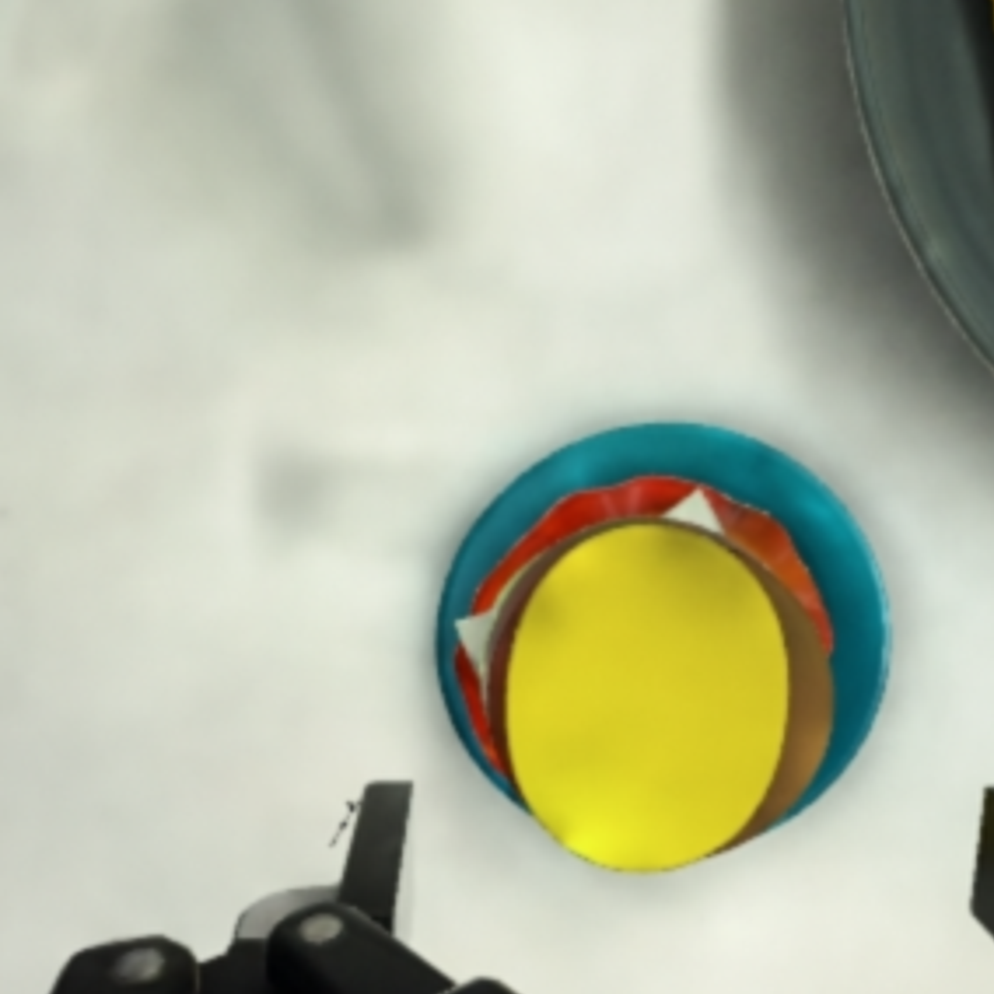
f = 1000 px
Question: How far should the jaws open to grab the yellow disc? Reply in plain English.
Answer: The width across the yellow disc works out to 53 mm.

Question: Tell me the distance from the viewpoint to the yellow disc. Reply in plain English.
Answer: In camera coordinates, the yellow disc has a depth of 196 mm.

